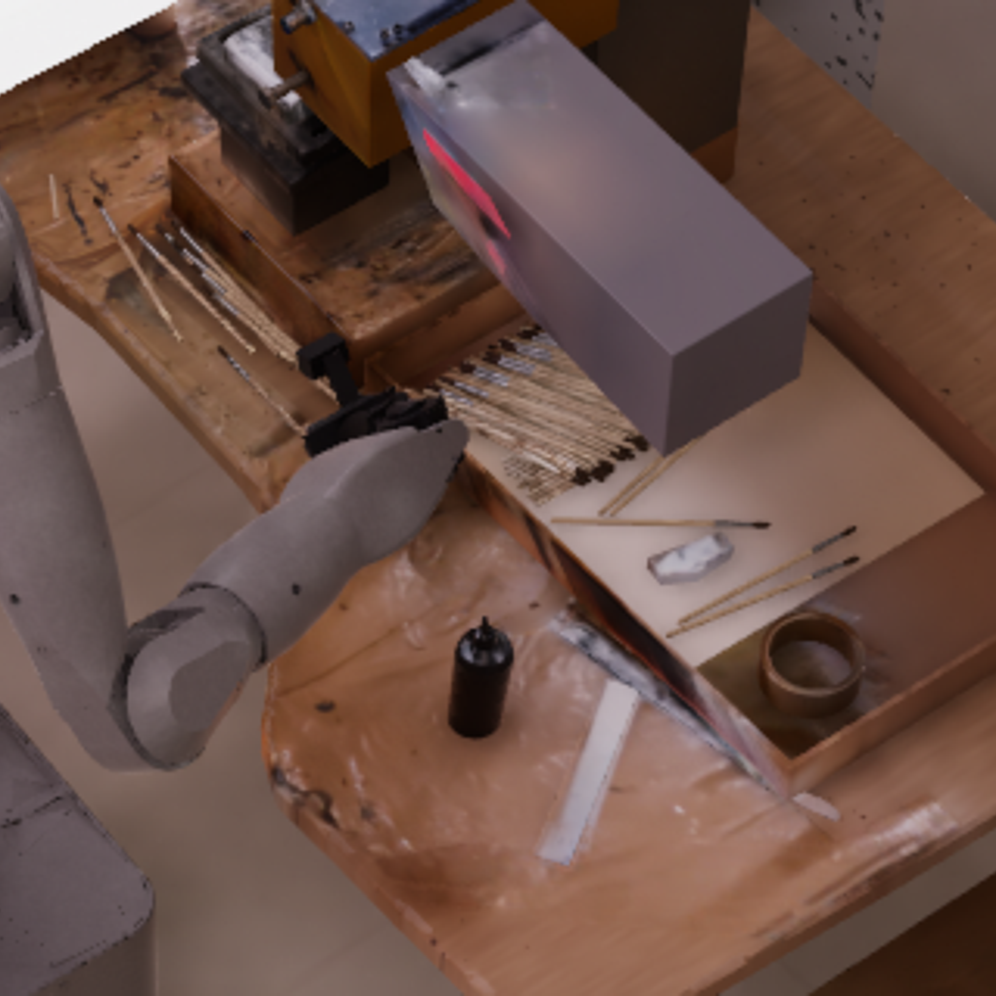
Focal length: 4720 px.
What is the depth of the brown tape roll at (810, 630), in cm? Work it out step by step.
Real span ~ 9.7 cm
Edge pixels: (757, 664), (864, 664)
Apparent span = 864 - 757 = 107 px
Depth = focal length * real span / apparent span = 4720 * 9.7 / 107 = 427.9 cm
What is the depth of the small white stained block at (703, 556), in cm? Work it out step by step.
Real span ~ 8.1 cm
Edge pixels: (654, 575), (734, 546)
Apparent span = sqrt((734 - 654)**2 + (575 - 546)**2) = 85 px
Depth = focal length * real span / apparent span = 4720 * 8.1 / 85 = 449.8 cm
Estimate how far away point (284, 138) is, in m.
4.387
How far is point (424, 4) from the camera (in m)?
4.107
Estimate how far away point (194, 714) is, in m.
3.907
